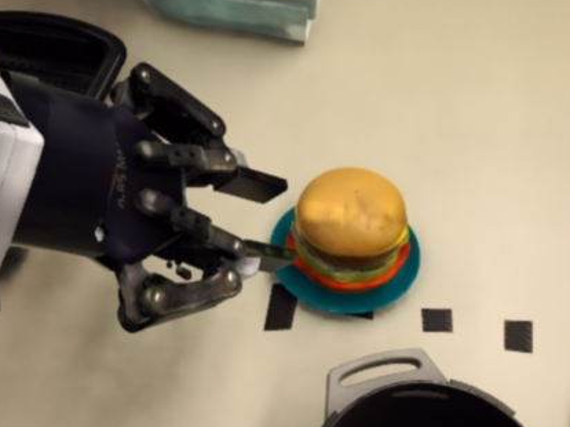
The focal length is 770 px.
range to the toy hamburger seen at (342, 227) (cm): 45.0
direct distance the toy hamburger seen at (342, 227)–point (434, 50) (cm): 27.7
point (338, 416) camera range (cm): 33.4
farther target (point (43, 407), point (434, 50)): point (434, 50)
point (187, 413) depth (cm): 43.4
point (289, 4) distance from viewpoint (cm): 62.8
